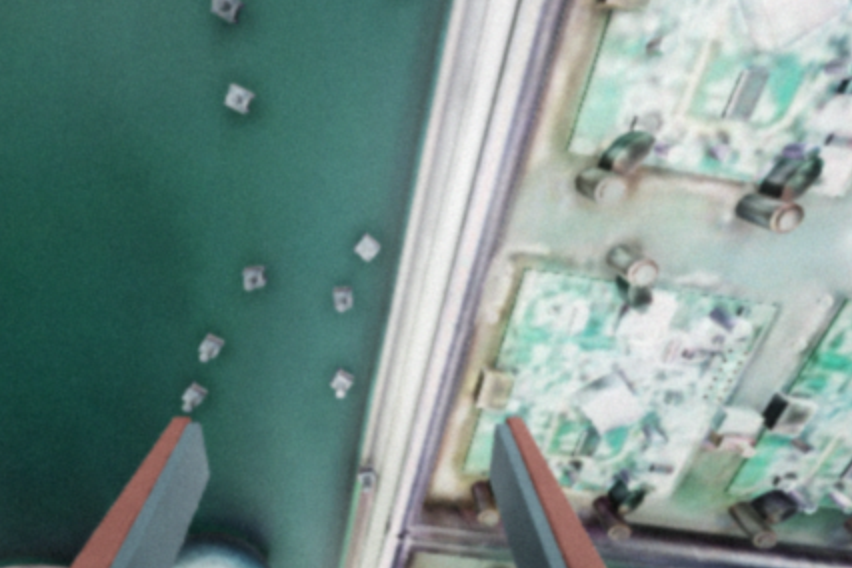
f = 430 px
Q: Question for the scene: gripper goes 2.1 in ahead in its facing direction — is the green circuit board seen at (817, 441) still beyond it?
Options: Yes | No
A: No
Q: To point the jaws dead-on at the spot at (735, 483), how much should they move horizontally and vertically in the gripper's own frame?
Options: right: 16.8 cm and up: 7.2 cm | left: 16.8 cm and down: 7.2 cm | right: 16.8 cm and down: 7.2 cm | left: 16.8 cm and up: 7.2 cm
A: right: 16.8 cm and down: 7.2 cm
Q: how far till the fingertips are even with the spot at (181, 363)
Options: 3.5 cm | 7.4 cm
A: 3.5 cm
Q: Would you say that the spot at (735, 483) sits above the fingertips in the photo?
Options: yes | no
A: no
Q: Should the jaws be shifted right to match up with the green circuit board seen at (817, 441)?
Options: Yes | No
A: Yes
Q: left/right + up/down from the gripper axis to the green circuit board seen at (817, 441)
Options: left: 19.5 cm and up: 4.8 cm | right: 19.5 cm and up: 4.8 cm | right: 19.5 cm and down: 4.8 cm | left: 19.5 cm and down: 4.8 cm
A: right: 19.5 cm and down: 4.8 cm
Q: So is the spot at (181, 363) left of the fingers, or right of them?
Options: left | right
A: left
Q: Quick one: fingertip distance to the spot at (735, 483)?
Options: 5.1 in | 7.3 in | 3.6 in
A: 7.3 in
